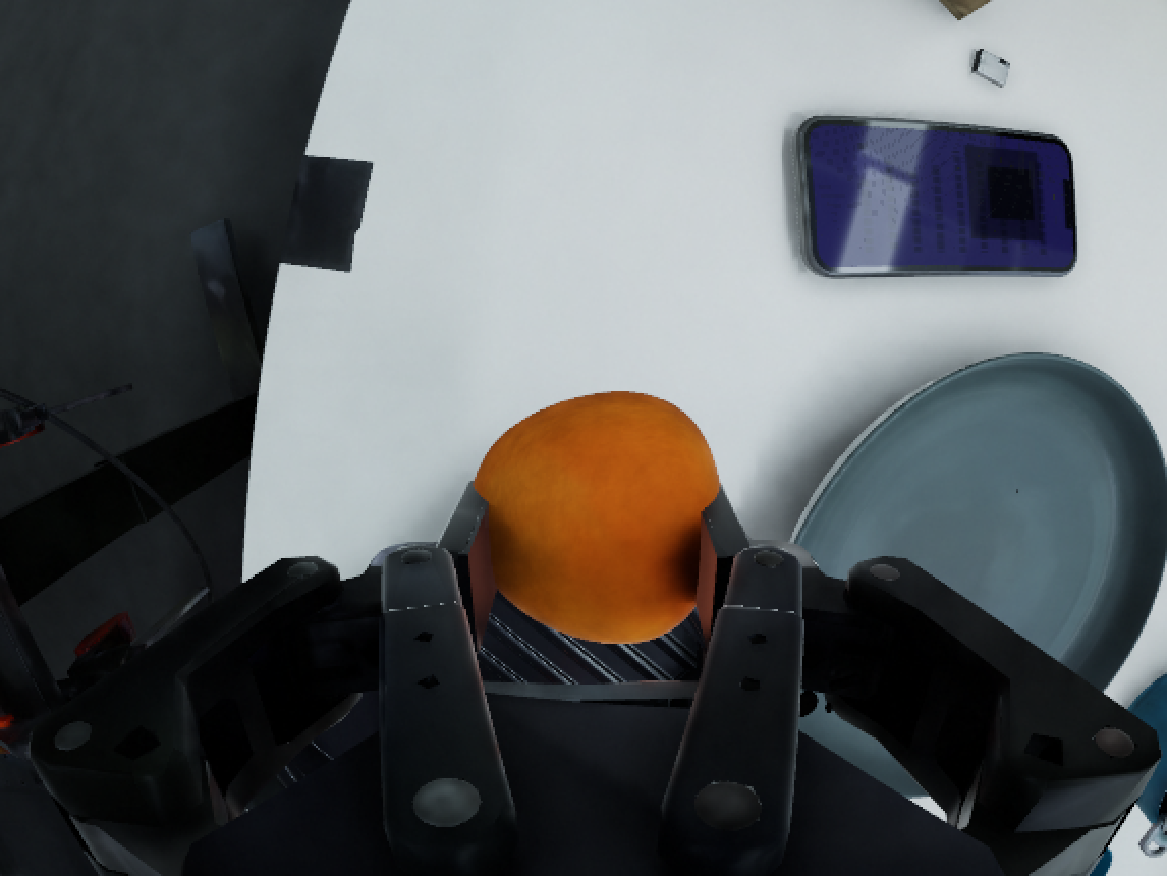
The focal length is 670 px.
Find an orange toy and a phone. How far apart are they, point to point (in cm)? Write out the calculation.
Orange toy: at (603, 546), depth ≈ 12.5 cm
Phone: at (954, 223), depth ≈ 26.2 cm
Difference in the image plane ≈ 19.8 cm
Depth difference = 26.2 − 12.5 = 13.7 cm
Total distance = √(difference in the image plane² + depth difference²) = √(19.8² + 13.7²) = 24.1 cm
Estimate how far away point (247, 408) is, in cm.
90.5
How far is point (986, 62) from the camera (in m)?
0.25
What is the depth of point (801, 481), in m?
0.30
